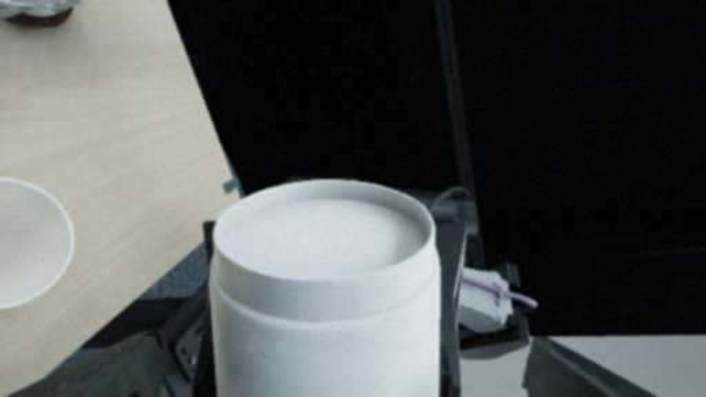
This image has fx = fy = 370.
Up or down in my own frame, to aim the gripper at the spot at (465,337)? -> Down.
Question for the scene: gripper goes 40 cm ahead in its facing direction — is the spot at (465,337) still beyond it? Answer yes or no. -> No.
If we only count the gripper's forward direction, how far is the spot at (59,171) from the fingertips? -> 30.0 cm.
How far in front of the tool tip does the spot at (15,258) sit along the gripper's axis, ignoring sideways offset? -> 18.2 cm.
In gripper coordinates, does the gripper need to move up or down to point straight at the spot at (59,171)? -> Down.
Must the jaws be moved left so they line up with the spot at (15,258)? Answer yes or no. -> Yes.
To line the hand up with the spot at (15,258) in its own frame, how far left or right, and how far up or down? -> Left 27.1 cm, down 8.6 cm.
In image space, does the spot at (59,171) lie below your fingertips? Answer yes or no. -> No.
